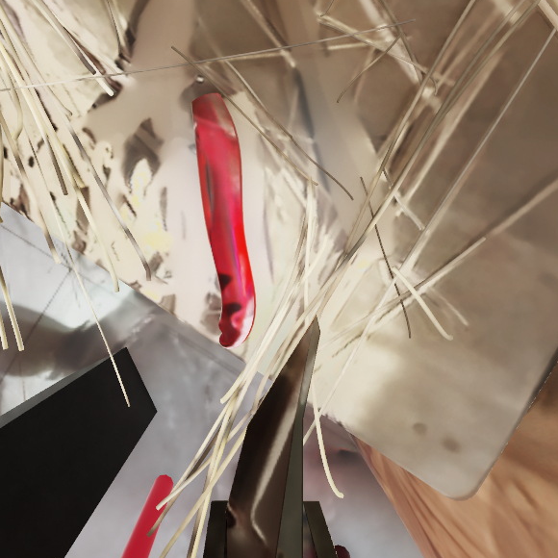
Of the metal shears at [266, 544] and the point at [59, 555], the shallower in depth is the metal shears at [266, 544].
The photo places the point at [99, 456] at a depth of 38.1 cm.
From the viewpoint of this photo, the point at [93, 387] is 42.3 cm away.
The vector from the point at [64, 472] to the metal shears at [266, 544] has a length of 31.3 cm.
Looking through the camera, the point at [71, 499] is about 31.6 cm away.
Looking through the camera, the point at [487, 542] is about 26.5 cm away.
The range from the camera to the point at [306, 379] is 12.5 cm.
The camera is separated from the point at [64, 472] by 32.0 cm.
